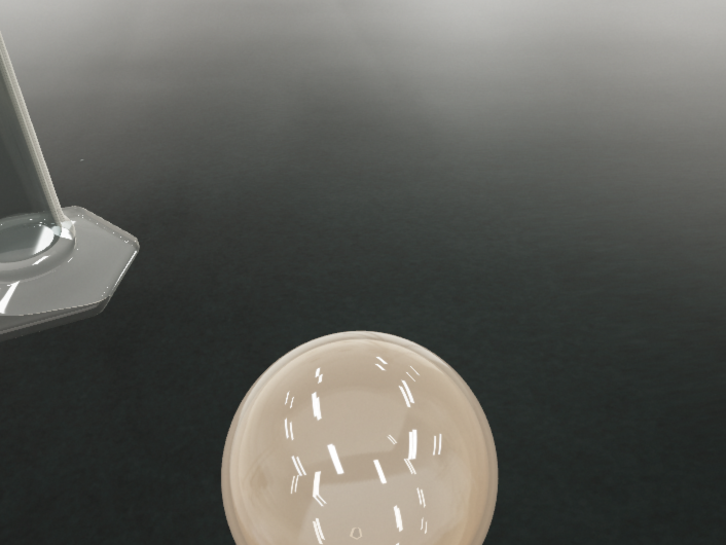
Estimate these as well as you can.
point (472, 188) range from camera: 23.2 cm
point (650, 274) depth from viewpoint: 19.1 cm
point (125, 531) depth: 11.7 cm
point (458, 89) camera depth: 31.8 cm
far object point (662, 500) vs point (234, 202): point (234, 202)
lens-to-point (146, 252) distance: 19.0 cm
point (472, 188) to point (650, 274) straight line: 7.5 cm
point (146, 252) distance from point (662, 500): 16.3 cm
